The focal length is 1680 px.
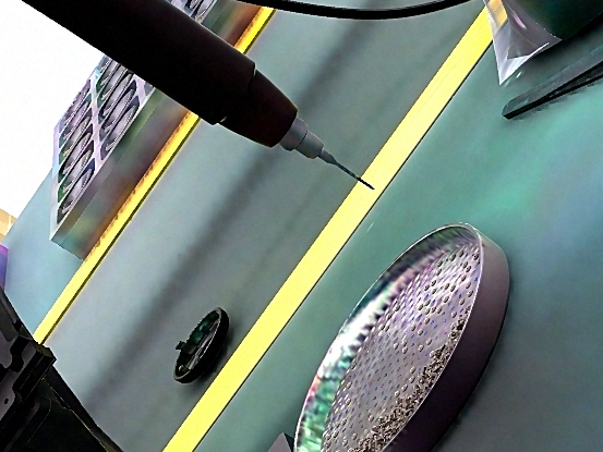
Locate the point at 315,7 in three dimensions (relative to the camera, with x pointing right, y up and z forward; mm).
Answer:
(7, 106, 817)

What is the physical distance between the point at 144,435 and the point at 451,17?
0.270 metres

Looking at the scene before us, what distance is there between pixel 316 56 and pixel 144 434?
0.270 metres

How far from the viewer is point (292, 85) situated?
3.387ft

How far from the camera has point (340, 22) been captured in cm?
101.8

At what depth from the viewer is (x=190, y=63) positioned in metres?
0.632

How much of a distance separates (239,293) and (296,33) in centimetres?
27.8

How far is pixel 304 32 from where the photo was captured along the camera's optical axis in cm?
108.4

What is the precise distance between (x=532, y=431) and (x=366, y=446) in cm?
9.8

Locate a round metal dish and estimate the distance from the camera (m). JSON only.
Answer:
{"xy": [429, 330], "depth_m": 0.618}

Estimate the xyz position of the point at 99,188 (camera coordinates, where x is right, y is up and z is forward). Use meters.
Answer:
(-0.151, 0.028, 1.256)

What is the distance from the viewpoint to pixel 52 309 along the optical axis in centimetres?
127.1

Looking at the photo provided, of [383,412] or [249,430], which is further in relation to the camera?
[249,430]

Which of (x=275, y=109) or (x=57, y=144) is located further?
(x=57, y=144)

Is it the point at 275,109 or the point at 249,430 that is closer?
the point at 275,109

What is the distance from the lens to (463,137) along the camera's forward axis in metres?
0.715

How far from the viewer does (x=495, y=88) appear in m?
0.715

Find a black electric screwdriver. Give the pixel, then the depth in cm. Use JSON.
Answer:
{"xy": [113, 15], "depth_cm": 62.2}

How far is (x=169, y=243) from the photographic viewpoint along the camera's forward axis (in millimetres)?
1078
